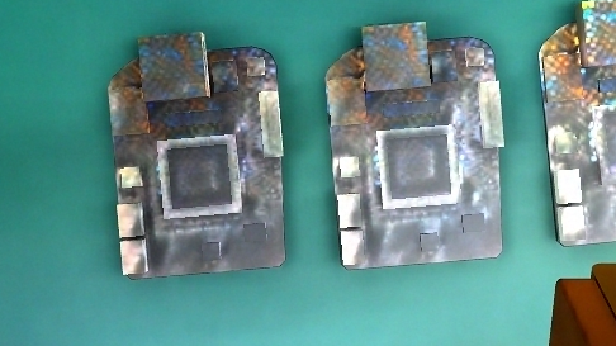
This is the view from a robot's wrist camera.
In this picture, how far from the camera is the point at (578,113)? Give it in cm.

It's about 21.2 cm away.

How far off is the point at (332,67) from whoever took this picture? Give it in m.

0.214 m or so.

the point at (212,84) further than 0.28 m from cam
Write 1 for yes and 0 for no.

0

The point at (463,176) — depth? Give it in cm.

Estimated at 21.3 cm.

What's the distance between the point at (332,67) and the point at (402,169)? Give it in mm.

Roughly 28 mm.

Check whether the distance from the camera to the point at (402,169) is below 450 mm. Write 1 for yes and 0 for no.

1

